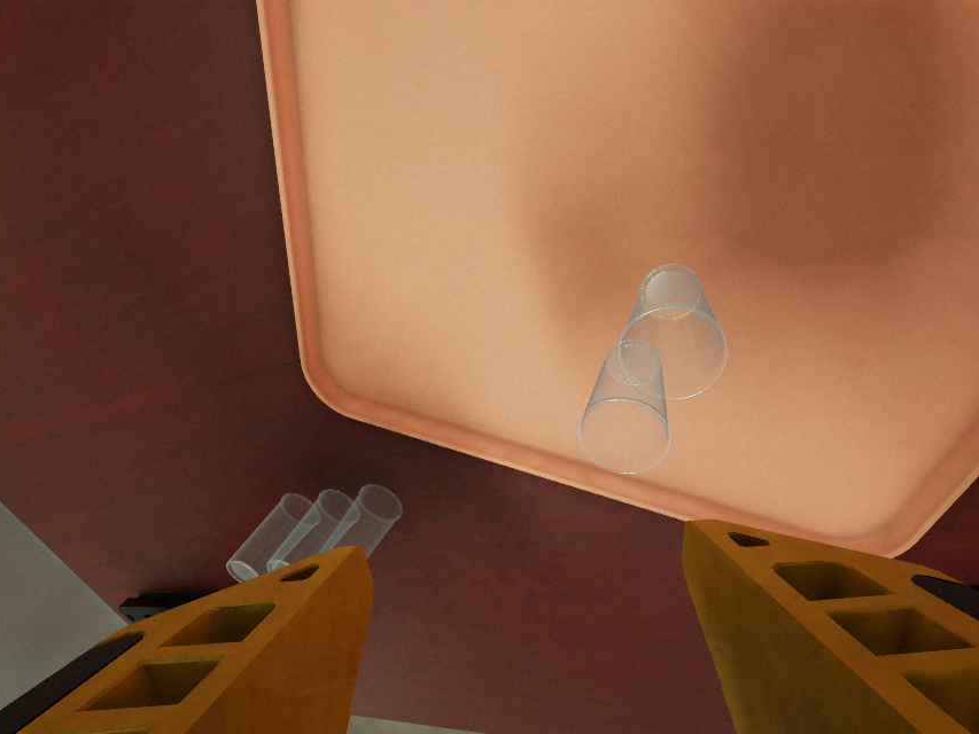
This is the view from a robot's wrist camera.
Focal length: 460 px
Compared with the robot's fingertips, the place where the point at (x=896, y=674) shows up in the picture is lower.
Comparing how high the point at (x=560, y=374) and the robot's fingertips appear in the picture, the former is higher.
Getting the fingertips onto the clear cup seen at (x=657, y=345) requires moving 5.3 cm right, 1.1 cm up and 8.7 cm forward.
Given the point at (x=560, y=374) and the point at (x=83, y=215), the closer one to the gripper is the point at (x=560, y=374).
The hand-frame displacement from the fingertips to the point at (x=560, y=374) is 2.2 cm right, 1.8 cm down and 12.4 cm forward.
